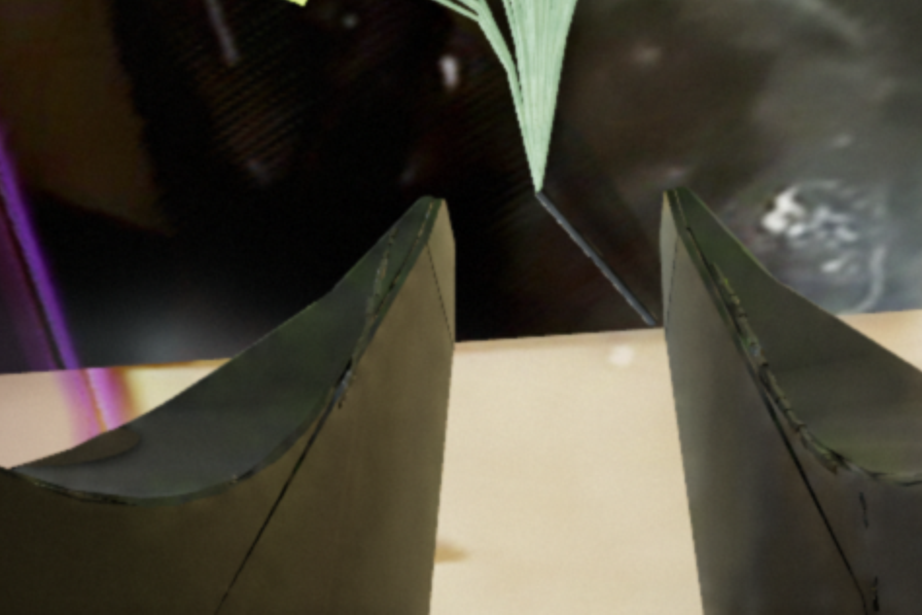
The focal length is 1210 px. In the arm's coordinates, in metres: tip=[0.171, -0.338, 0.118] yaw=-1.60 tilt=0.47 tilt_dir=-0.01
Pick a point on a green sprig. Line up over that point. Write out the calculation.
Green sprig: pixel (543, 28)
Where the gripper would land: (555, 57)
Offset right in the picture ≈ -0.002 m
Offset up in the picture ≈ 0.004 m
Picture right, in the arm's axes = (cos(yaw), sin(yaw)) = (cos(-1.60), sin(-1.60)) = (-0.029, -1.000)
Picture up, in the arm's axes = (-sin(yaw), cos(yaw)) = (1.000, -0.029)
Move = offset right * picture right + offset up * picture up = -0.002 * (-0.029, -1.000) + 0.004 * (1.000, -0.029) = (0.004, 0.002) m
Target = tip + move = (0.171, -0.338) + (0.004, 0.002) = (0.175, -0.336) m
Distance to move = sqrt(0.004^2 + 0.002^2) = 0.004 m
Already lined up (within 0.02 m)? 0.004 < 0.02, so yes
